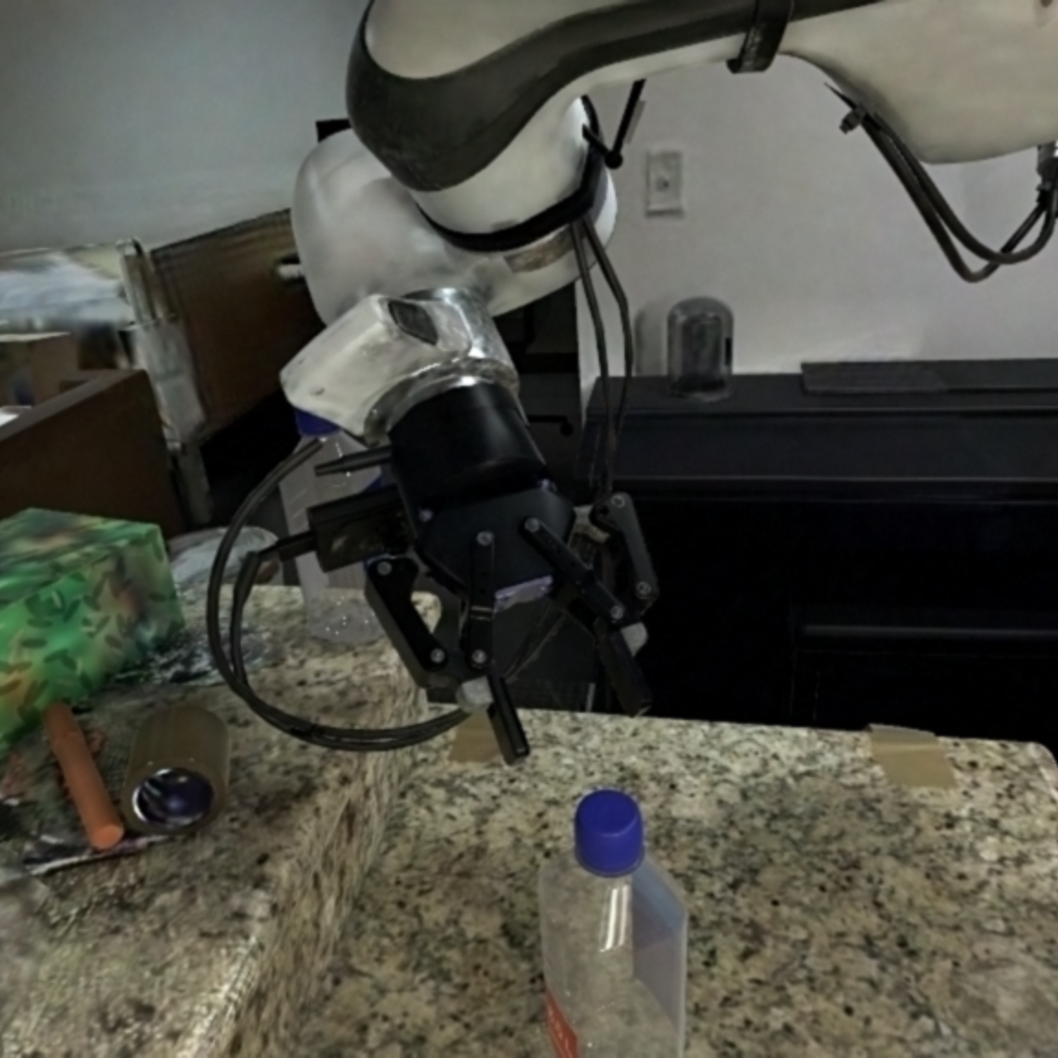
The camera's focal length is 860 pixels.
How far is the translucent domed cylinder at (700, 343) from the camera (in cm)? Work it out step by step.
Physical span ≈ 17.8 cm
Opposite edges: (700, 296), (700, 396)
Apparent span = 396 − 296 = 100 px
Distance from the camera = focal length × physical span / apparent span = 860 × 17.8 / 100 = 153.1 cm
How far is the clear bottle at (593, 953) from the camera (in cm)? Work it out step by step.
Physical span ≈ 7.1 cm
Opposite edges: (542, 956), (688, 949)
Apparent span = √((688 − 542)² + (956 − 949)²) = 146 px
Distance from the camera = focal length × physical span / apparent span = 860 × 7.1 / 146 = 41.8 cm
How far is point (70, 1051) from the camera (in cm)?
36.8
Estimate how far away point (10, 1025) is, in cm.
38.1
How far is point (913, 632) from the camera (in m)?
1.394
